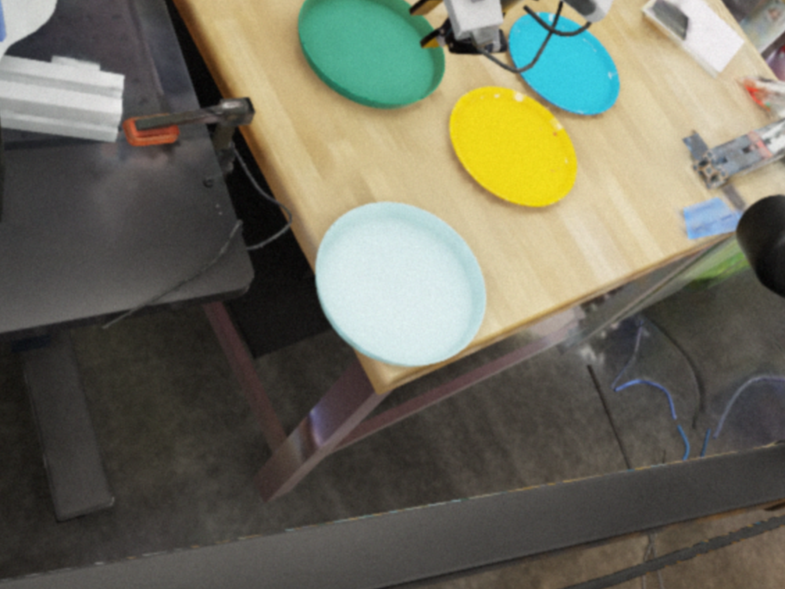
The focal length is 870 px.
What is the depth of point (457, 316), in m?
0.917
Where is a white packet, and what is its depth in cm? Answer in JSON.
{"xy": [709, 38], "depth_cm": 138.8}
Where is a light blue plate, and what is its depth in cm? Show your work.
Location: (424, 314)
Opposite edges: (336, 221), (463, 348)
Span in pixels = √((463 − 336)² + (348 − 221)²) = 180 px
True span ≈ 18.5 cm
Distance from the camera = focal length × true span / span in pixels = 870 × 18.5 / 180 = 89.4 cm
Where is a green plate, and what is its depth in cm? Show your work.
Location: (348, 50)
Opposite edges: (304, 2), (434, 89)
Span in pixels = √((434 − 304)² + (89 − 2)²) = 156 px
True span ≈ 18.4 cm
Distance from the camera = focal length × true span / span in pixels = 870 × 18.4 / 156 = 102.6 cm
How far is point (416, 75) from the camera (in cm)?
106.6
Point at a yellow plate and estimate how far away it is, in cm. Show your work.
Location: (530, 145)
Opposite edges: (462, 96), (564, 197)
Span in pixels = √((564 − 462)² + (197 − 96)²) = 144 px
True span ≈ 17.8 cm
Distance from the camera = focal length × true span / span in pixels = 870 × 17.8 / 144 = 107.5 cm
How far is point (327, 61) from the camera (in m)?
1.011
